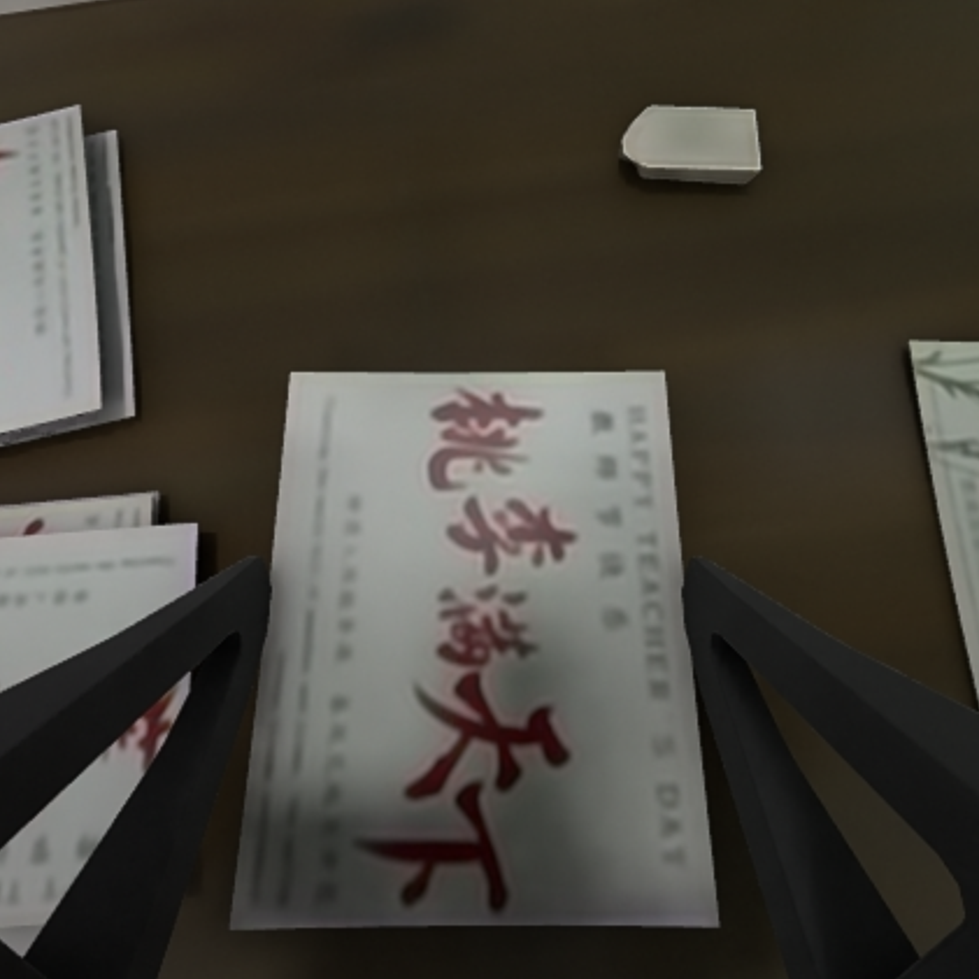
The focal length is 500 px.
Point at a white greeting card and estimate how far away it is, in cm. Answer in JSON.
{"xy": [394, 738], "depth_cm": 10.1}
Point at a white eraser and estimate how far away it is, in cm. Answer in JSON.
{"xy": [719, 156], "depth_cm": 16.6}
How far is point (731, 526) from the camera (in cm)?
14.7
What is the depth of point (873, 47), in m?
0.19
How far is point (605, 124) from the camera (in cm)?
18.3
